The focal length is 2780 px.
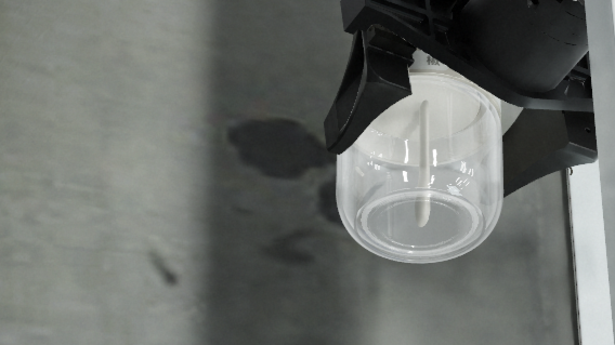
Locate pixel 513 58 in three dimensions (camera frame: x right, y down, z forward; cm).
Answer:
(9.4, -5.2, 127.0)

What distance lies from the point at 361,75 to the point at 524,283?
5.86 inches

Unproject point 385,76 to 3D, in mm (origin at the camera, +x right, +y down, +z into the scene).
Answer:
(36, -44, 1274)

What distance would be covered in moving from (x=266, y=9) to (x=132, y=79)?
0.086 meters

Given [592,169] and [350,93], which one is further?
[592,169]

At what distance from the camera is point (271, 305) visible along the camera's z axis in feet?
4.546

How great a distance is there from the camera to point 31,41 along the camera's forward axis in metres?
1.499

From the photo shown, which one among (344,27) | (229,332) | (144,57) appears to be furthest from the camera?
(144,57)

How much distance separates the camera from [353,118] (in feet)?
4.284

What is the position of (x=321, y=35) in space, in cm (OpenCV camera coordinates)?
(0.7, -7.4, 149.5)

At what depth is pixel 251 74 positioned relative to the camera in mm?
1480

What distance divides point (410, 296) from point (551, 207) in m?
0.091

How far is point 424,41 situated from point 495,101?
9.0 centimetres

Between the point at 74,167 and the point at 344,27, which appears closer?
the point at 344,27

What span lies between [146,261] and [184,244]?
21 millimetres

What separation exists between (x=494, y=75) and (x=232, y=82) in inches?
9.29

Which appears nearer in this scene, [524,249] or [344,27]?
[344,27]

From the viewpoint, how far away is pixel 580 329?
135.8 centimetres

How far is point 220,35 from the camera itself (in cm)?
149.8

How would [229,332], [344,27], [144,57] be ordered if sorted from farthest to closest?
[144,57]
[229,332]
[344,27]

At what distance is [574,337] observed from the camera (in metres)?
1.367

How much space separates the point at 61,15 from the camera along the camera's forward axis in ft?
4.955

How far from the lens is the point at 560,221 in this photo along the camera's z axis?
4.632 ft
